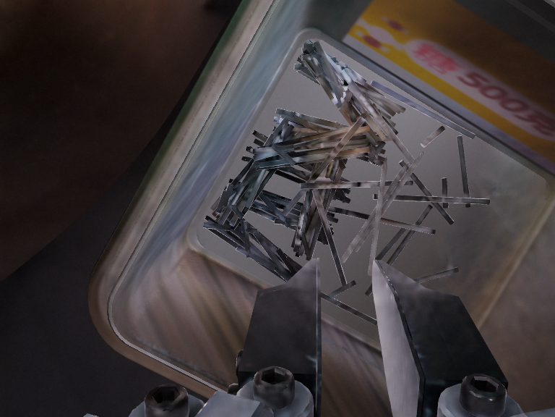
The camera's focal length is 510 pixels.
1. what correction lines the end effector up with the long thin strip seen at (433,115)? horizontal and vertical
right 2.1 inches, then up 0.9 inches
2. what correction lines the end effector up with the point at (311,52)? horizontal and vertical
left 0.4 inches, then up 2.1 inches
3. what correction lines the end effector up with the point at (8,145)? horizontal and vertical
left 3.6 inches, then up 1.1 inches
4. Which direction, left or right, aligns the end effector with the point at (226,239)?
left
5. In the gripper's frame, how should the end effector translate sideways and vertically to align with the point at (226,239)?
left 2.1 inches, then down 1.5 inches
